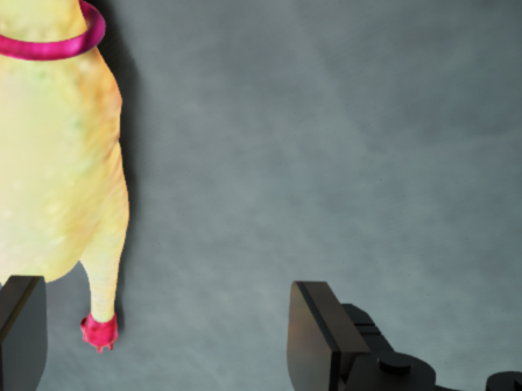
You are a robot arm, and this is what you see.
<question>Tell me the distance between the camera and the yellow rubber chicken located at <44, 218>.
1) 26cm
2) 82cm
3) 146cm
4) 46cm</question>
<answer>1)</answer>
<question>So is the yellow rubber chicken left of the fingers, or right of them?
1) right
2) left</question>
<answer>2)</answer>
<question>From the wrist camera view, how far is pixel <368, 104> from the fingertips?
1) 15cm
2) 28cm</question>
<answer>1)</answer>
